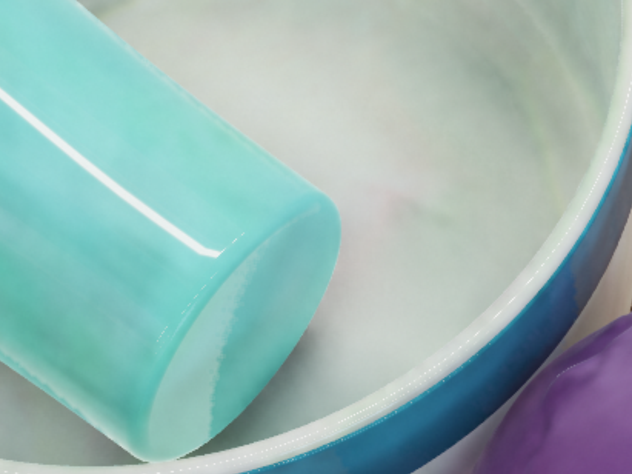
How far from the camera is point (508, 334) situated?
1.304 feet

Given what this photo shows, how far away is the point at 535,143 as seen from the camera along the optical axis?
0.47 m

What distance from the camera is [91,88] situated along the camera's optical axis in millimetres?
435

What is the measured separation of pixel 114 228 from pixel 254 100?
6.1 cm

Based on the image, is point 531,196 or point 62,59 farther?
point 531,196

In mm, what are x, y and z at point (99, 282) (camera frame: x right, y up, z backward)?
(-27, -6, -425)

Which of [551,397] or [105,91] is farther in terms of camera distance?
[105,91]

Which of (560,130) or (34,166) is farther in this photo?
(560,130)

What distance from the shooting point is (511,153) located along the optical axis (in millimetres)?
473

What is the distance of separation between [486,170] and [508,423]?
7.5cm

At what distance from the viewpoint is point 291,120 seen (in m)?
0.48

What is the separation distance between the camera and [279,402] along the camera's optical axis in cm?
45.7

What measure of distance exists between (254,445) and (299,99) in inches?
3.93

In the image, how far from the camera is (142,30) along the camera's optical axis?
1.606 ft

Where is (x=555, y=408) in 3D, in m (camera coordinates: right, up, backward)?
(0.027, -0.020, -0.397)

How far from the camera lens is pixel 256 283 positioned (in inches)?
17.03
